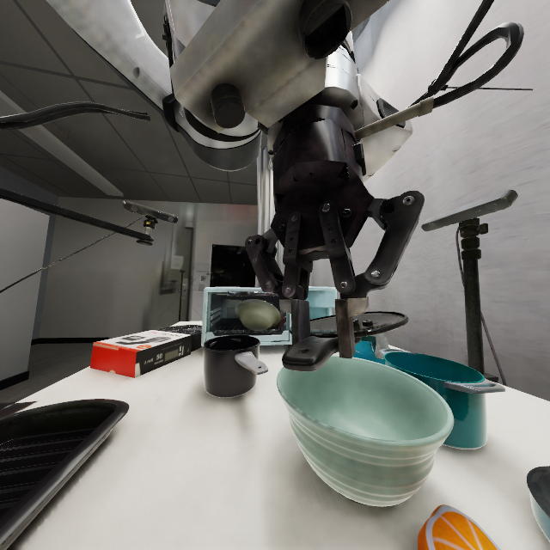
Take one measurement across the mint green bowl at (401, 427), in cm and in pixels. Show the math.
Real size ≈ 15.5 cm
Edges: (324, 481), (383, 364)
Apparent size = √((383 - 324)² + (481 - 364)²) = 131 px
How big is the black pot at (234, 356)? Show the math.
Real size ≈ 13.2 cm
Edges: (233, 335), (237, 396)
Apparent size = √((237 - 233)² + (396 - 335)²) = 61 px
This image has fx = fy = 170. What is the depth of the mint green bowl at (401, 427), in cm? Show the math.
Depth = focal length · real size / apparent size = 170 · 15.5 / 131 = 20.1 cm
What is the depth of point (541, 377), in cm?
44.2
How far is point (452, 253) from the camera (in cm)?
63.6
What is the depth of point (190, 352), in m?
0.525
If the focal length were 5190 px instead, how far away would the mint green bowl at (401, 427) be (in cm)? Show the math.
Depth = focal length · real size / apparent size = 5190 · 15.5 / 131 = 614.1 cm
